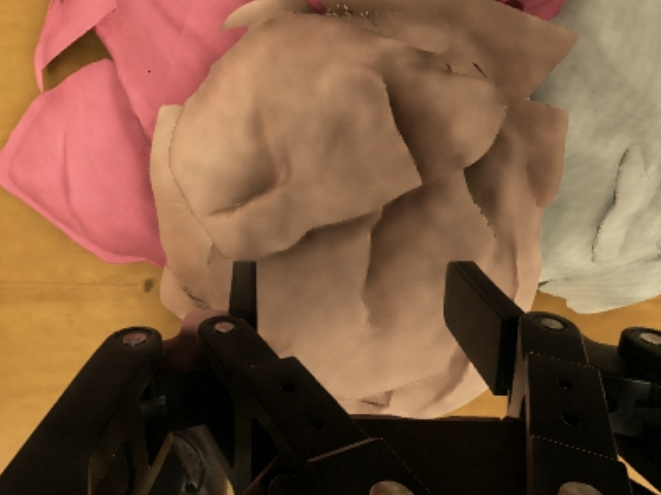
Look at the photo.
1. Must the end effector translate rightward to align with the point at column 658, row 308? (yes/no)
Yes
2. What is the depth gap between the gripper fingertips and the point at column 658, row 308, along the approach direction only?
9.2 centimeters from the fingertips.
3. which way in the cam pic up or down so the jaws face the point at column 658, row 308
Go down.
